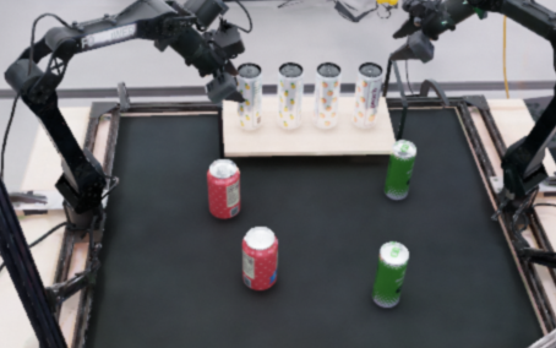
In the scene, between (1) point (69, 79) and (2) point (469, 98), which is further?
(1) point (69, 79)

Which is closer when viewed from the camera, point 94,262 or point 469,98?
point 94,262

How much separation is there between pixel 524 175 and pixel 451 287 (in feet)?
0.915

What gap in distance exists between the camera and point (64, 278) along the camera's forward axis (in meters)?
1.355

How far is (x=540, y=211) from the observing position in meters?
1.522

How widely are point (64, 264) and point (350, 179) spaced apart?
2.059 ft

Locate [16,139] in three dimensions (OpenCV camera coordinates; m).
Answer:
(-1.056, -0.145, 2.890)

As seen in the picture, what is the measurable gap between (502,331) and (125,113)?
100.6cm

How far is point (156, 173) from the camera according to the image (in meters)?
1.581

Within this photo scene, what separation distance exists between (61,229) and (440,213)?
0.796m

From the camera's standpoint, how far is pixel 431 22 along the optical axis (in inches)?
55.01

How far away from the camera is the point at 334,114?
1.604m

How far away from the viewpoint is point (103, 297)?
1.348 m

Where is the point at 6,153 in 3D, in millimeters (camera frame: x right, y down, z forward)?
(-1070, -83, 2829)

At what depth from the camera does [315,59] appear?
3.331 m

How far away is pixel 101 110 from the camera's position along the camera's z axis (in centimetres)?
169.6

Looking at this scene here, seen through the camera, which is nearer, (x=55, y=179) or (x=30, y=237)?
(x=30, y=237)
